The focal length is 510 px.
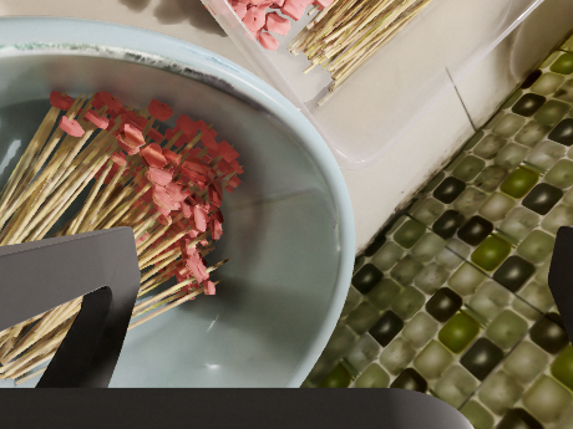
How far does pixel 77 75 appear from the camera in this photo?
26.6 cm

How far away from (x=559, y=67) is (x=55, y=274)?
1.856 feet

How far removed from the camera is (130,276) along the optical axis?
0.354 ft

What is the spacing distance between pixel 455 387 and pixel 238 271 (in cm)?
19.5

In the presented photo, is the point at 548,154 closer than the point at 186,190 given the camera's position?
No

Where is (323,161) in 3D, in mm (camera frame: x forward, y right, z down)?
(306, 23, -33)

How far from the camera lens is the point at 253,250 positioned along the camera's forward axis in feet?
1.33

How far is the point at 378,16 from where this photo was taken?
0.40 meters

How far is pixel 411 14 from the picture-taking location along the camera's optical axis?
40.2 centimetres

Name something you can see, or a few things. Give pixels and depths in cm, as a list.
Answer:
- stick [208, 287]: 40.3 cm

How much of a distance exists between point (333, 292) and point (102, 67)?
21.4 centimetres

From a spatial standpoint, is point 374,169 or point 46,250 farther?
point 374,169

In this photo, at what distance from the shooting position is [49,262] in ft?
0.25

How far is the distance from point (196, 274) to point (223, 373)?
88 millimetres

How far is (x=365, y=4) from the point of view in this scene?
0.39 meters

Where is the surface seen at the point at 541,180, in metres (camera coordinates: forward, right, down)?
(0.455, 0.235, -0.031)

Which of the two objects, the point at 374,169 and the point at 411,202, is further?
the point at 411,202

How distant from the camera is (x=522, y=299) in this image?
0.41 metres
